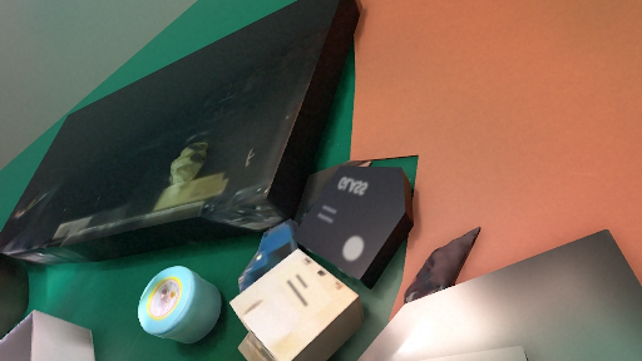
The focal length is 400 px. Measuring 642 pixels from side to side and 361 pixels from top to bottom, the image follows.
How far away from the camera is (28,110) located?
1.795 meters

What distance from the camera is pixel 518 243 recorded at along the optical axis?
231 mm

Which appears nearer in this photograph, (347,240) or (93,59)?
(347,240)

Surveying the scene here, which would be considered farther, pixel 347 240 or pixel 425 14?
pixel 425 14

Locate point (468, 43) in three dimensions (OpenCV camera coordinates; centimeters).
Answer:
(12.3, -11.5, 33.5)

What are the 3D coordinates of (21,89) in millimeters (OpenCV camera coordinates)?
(-1302, -396, 1738)

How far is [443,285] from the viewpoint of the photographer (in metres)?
0.229

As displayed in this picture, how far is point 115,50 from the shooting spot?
1.826m

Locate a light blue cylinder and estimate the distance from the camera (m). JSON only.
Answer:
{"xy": [179, 315], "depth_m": 0.274}

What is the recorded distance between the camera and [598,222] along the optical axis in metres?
0.218

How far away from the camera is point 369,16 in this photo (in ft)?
1.382

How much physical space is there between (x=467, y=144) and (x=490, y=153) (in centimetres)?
1.8

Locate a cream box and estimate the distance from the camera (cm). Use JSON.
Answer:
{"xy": [322, 317], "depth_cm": 22.5}

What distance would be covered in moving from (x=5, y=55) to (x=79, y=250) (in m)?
1.751

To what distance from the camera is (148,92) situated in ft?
1.579

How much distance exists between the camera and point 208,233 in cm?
33.3

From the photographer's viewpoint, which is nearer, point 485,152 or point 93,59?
point 485,152

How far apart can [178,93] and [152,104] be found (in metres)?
0.040
